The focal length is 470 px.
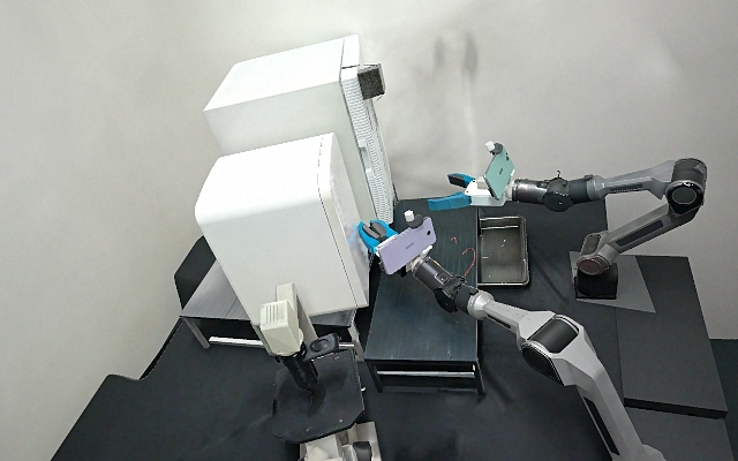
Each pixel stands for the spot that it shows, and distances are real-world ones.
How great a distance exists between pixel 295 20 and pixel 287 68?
0.746ft

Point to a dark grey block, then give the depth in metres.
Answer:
(374, 85), 1.103 metres

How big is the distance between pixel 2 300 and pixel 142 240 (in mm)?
486

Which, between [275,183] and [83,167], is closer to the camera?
[275,183]

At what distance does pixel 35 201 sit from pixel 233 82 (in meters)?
0.597

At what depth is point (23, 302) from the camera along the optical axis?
1.171 m

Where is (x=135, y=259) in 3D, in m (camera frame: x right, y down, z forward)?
(-0.761, 0.096, 1.539)

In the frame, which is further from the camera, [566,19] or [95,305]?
[95,305]

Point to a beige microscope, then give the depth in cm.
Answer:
[325,401], 95.8 cm

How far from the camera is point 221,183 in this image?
40.01 inches

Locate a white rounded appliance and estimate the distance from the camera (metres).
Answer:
(293, 189), 0.947 metres

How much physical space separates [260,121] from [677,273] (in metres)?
1.131

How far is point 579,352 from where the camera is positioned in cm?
77.5

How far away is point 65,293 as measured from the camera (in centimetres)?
128.3

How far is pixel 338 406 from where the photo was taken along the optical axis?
94.3cm

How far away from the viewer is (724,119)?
1.292 meters

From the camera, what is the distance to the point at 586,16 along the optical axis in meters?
1.202

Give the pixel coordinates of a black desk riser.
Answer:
(403, 327)

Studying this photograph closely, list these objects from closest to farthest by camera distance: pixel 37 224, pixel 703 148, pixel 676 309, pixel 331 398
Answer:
pixel 331 398 → pixel 676 309 → pixel 37 224 → pixel 703 148

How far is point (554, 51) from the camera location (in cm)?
127.2

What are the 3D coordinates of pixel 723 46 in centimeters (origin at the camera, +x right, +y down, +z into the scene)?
(88.7, -46.0, 118.1)
